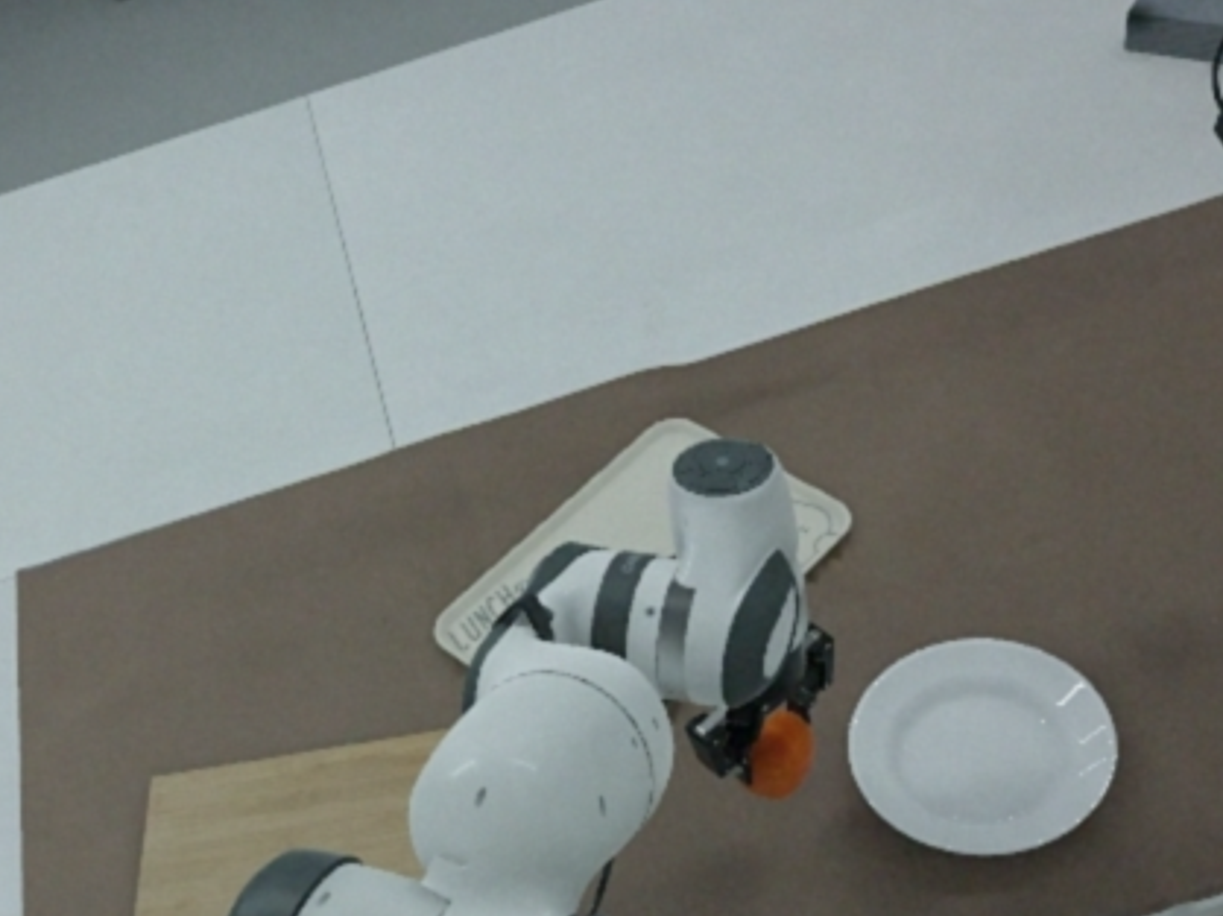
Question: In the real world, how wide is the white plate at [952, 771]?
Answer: about 0.22 meters

